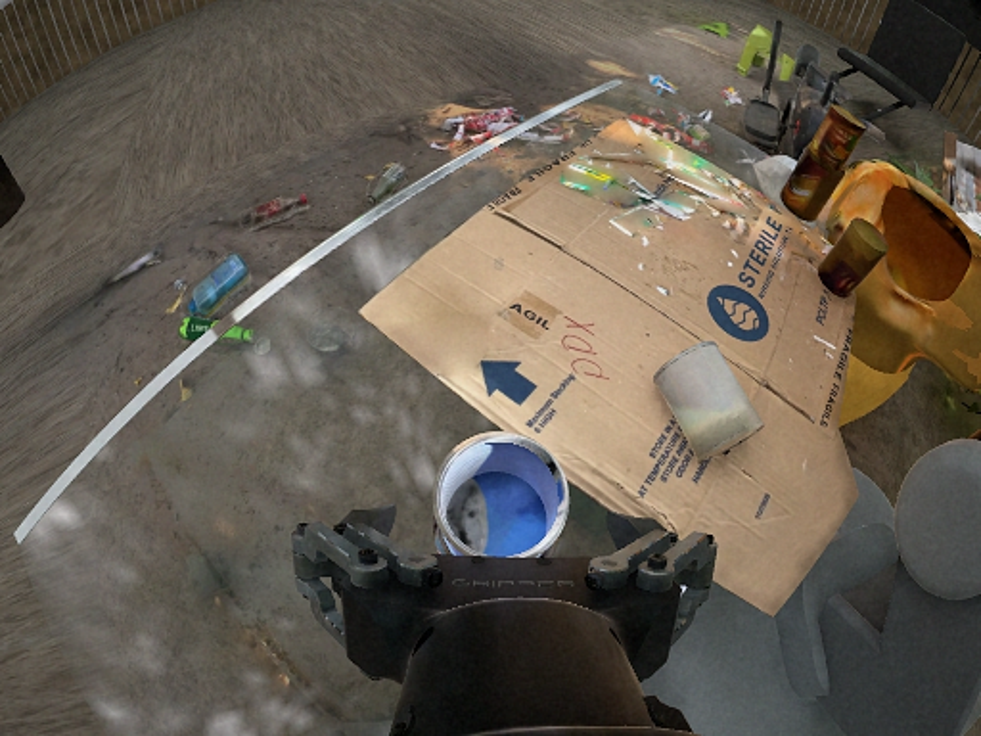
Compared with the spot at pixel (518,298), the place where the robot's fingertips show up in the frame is lower.
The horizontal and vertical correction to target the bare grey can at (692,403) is 17.6 centimetres to the right and 4.1 centimetres up.
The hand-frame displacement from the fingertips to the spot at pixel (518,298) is 2.5 centimetres to the right, 15.0 centimetres up and 26.3 centimetres forward.
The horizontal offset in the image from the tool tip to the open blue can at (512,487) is 0.9 centimetres to the right.
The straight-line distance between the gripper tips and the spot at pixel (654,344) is 31.6 centimetres.
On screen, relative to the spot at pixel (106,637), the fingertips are higher.
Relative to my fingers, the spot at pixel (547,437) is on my right.
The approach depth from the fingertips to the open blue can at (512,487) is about 5.6 centimetres.
